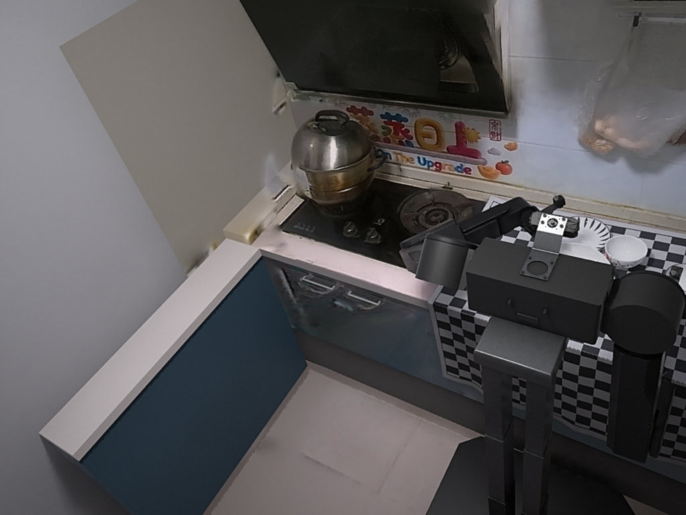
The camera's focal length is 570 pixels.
> Tell me which of the white bowl seen at (x=632, y=247) and the metal steamer pot seen at (x=323, y=162) is more distant from the lens.
The metal steamer pot
> Tell me which of point (x=7, y=147) and point (x=305, y=142) is more distant from the lens.
Point (x=305, y=142)
> Tell me which of point (x=365, y=372) and point (x=355, y=126) is more distant from the lens.
Point (x=365, y=372)
> Tell me which of point (x=98, y=332) and point (x=638, y=306) is more distant from the lens.
Point (x=98, y=332)
> please estimate depth for point (x=83, y=452)
In feet, please.
5.5 feet
> Give an estimate of the distance between the metal steamer pot seen at (x=323, y=162) and the white bowl seen at (x=632, y=247). In feet, please.
3.4 feet
